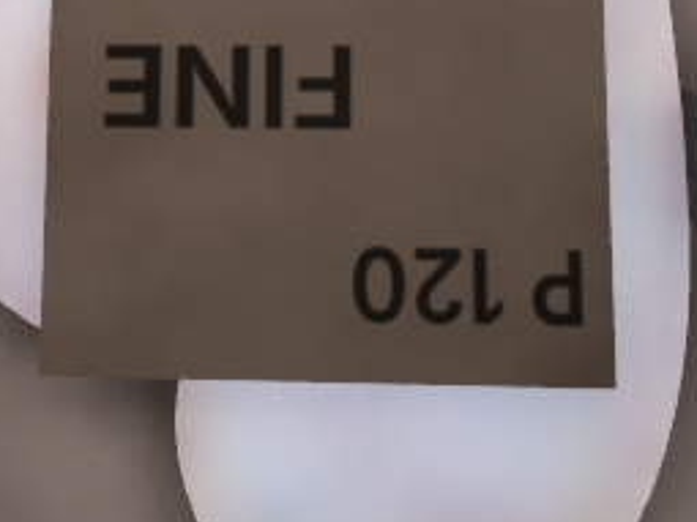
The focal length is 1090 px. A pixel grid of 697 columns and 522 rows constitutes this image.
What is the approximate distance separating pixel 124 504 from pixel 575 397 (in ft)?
0.17

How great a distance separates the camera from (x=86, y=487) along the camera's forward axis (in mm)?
129

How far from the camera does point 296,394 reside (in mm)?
115

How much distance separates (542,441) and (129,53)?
0.06 meters

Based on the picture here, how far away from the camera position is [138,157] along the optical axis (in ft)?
0.37

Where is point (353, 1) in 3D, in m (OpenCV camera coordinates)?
(0.000, -0.027, 0.116)

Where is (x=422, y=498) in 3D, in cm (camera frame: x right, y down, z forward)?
(0.7, 2.4, 11.6)

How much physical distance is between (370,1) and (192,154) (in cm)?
2.5

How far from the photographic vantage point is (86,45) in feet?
0.37

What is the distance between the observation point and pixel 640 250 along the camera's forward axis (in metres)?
0.12

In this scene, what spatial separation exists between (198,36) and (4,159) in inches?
0.98

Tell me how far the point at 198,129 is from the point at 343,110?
0.050 feet

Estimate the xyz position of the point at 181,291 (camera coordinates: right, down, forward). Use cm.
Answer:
(-1.7, 0.3, 11.2)

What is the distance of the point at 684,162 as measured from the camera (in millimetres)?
122

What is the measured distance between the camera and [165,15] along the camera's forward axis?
0.11 meters

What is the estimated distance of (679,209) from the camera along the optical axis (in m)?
0.12

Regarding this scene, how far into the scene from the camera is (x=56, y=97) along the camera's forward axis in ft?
0.37

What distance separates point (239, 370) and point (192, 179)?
20 millimetres
